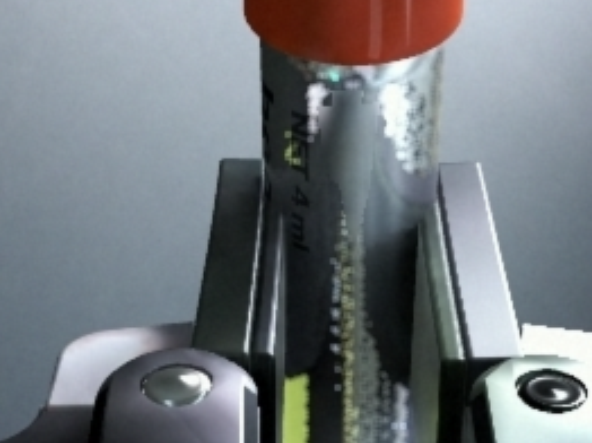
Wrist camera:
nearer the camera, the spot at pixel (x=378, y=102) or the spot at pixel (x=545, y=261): The spot at pixel (x=378, y=102).
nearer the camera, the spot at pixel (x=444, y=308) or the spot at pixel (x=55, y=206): The spot at pixel (x=444, y=308).
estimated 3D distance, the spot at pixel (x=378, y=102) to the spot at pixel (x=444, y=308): 1.9 centimetres.
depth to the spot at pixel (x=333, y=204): 13.9 centimetres.
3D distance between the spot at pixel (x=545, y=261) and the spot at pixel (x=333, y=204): 30.9 centimetres.
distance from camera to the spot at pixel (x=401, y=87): 13.3 centimetres.
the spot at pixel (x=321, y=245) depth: 14.3 centimetres.
